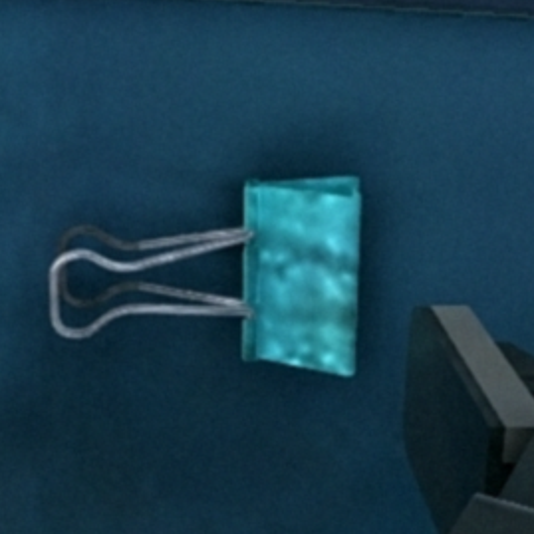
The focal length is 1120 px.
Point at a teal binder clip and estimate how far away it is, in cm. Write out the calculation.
Pixel: (280, 276)
Endpoints: (51, 265), (357, 276)
Apparent span = √((357 - 51)² + (276 - 265)²) = 306 px
True span ≈ 5.0 cm
Depth = focal length · true span / apparent span = 1120 · 5.0 / 306 = 18.3 cm
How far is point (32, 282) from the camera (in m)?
0.20
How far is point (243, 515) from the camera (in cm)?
21.2
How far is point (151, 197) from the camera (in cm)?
19.7
